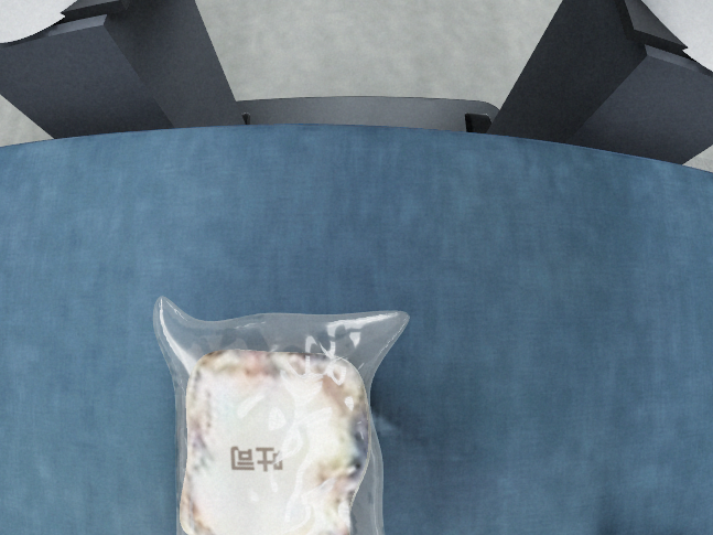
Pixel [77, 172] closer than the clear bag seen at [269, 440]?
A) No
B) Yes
A)
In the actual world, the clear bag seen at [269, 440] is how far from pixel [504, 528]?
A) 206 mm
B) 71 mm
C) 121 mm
C)
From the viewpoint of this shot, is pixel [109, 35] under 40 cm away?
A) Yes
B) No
A)
